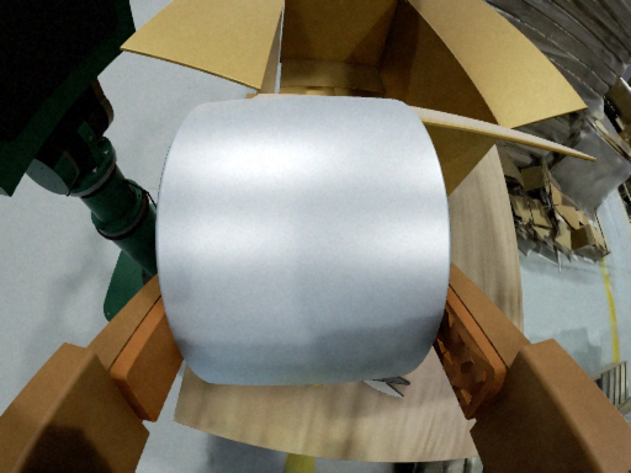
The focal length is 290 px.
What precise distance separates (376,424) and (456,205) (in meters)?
0.459

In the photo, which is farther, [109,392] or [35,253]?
[35,253]

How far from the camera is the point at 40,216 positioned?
3.717 ft

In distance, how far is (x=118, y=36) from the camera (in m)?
0.277

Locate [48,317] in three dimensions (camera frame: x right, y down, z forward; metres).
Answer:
(-1.326, 0.401, 0.934)

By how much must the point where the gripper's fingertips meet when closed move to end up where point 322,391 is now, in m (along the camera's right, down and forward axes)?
(0.012, 0.215, 0.310)

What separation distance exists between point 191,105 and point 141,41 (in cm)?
172.2

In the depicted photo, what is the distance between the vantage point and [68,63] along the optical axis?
205 mm

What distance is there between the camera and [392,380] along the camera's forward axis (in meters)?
0.385

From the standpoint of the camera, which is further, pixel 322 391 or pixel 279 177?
pixel 322 391

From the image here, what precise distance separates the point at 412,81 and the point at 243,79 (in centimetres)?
43.0

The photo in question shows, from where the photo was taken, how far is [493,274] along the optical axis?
1.654 ft

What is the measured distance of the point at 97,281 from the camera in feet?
3.508

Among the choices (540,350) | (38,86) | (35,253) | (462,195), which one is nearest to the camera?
(540,350)

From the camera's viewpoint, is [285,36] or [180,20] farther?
[285,36]

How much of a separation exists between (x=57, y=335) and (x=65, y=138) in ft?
4.043

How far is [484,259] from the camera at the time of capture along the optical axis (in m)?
0.516

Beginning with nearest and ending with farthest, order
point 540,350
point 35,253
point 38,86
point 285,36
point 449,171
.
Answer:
point 540,350, point 38,86, point 449,171, point 285,36, point 35,253

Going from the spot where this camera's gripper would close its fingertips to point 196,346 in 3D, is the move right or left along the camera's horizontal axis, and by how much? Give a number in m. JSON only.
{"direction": "left", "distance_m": 0.020}

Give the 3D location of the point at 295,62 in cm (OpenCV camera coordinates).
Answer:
(-5.6, -48.4, 68.9)

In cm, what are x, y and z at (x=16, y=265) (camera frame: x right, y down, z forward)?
(-171.9, 16.7, 98.4)

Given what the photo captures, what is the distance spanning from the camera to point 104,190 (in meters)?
0.412

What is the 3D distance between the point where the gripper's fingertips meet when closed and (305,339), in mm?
19

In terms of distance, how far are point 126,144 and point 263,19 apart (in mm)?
1588

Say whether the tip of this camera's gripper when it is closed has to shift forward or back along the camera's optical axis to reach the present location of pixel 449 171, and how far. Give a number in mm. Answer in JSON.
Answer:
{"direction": "forward", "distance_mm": 290}

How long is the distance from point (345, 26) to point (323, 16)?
66 mm

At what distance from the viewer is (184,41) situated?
0.208 m
